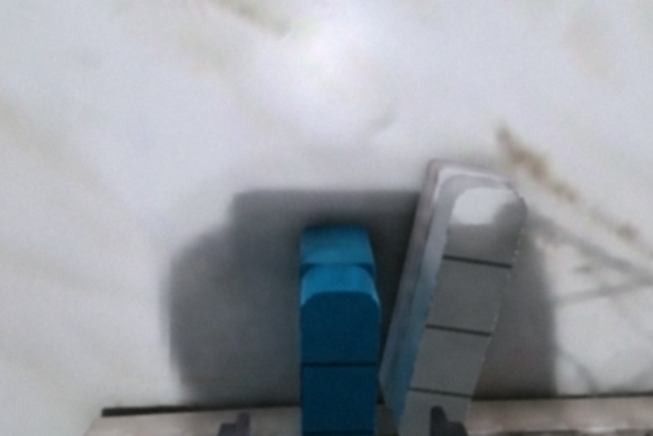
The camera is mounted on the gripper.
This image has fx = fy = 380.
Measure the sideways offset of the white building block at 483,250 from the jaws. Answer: 5.8 centimeters right
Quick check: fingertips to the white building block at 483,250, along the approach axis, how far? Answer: around 2.6 centimeters
